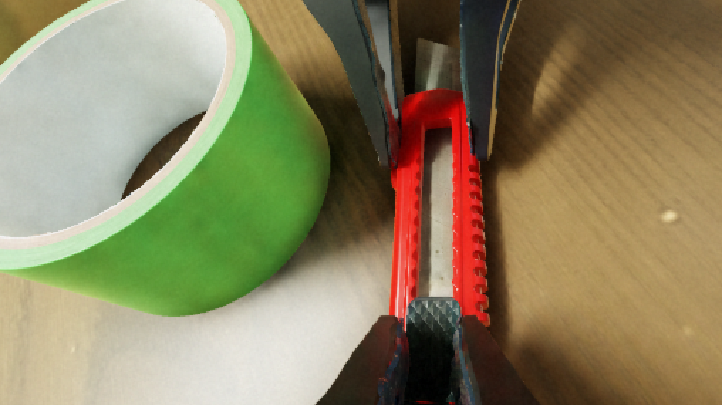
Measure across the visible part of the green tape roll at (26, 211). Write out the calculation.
True size ~ 9.7 cm
Edges: (34, 35), (219, 308)
Apparent size = sqrt((219 - 34)**2 + (308 - 35)**2) = 330 px
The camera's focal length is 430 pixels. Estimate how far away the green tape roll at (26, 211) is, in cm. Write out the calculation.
Distance = focal length * true size / apparent size = 430 * 9.7 / 330 = 12.6 cm
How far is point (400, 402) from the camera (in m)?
0.085
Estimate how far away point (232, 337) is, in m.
0.123
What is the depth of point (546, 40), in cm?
14.7
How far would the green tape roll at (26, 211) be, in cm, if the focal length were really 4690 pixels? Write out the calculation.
Distance = focal length * true size / apparent size = 4690 * 9.7 / 330 = 137.9 cm
